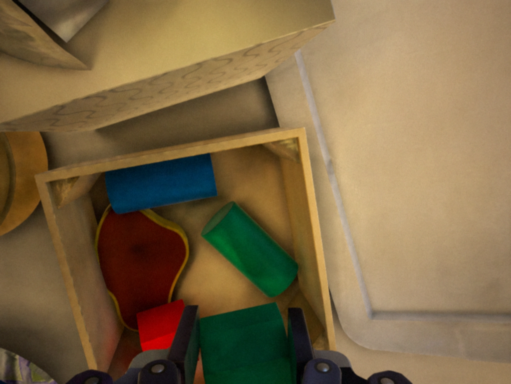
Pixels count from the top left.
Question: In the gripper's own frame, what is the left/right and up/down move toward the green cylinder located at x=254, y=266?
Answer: 4 mm right, 3 mm up

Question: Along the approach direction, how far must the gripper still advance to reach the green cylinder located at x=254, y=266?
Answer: 60 mm

